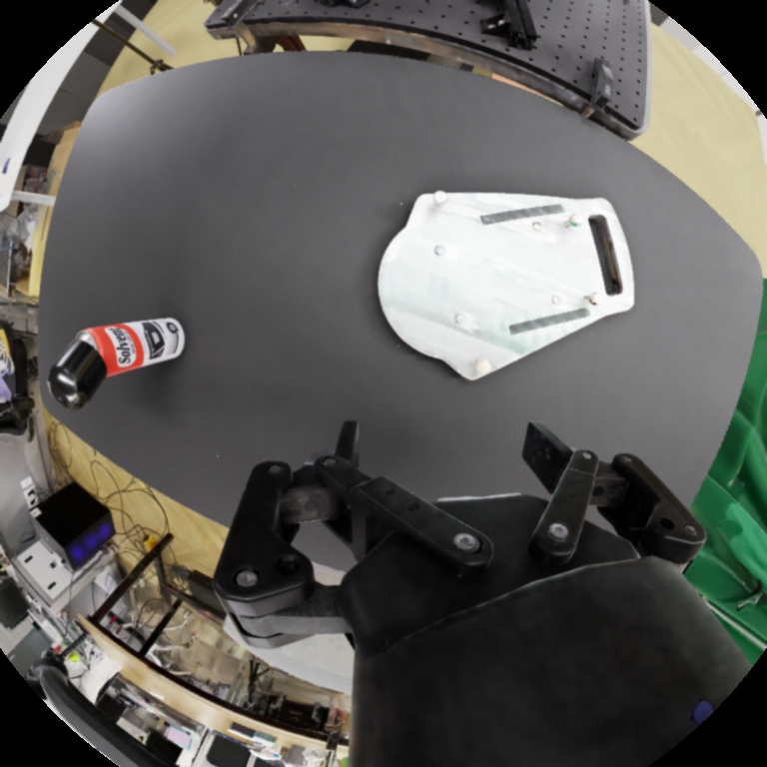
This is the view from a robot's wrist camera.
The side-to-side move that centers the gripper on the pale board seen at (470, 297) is 54 mm to the right.
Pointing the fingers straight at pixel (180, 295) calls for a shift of 285 mm to the left and 79 mm up.
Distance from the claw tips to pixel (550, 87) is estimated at 431 mm.
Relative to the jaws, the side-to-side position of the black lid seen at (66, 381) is 298 mm to the left.
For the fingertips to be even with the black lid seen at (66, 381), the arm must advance 18 mm.
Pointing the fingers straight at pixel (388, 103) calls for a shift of 23 mm to the left and 294 mm up.
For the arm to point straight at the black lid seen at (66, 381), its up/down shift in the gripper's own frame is 22 mm up.
